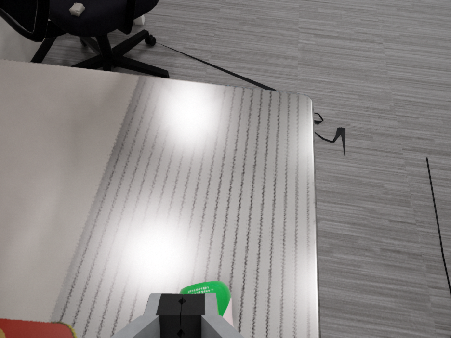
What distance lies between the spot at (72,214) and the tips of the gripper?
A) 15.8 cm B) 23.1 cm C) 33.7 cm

B

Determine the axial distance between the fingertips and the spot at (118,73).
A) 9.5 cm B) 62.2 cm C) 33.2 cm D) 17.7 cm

C

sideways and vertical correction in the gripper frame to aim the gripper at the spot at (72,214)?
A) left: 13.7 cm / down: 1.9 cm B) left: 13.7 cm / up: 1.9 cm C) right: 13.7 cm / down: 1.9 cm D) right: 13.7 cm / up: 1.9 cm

A

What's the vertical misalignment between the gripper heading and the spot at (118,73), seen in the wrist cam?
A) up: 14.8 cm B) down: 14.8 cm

A

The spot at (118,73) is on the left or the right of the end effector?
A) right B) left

B

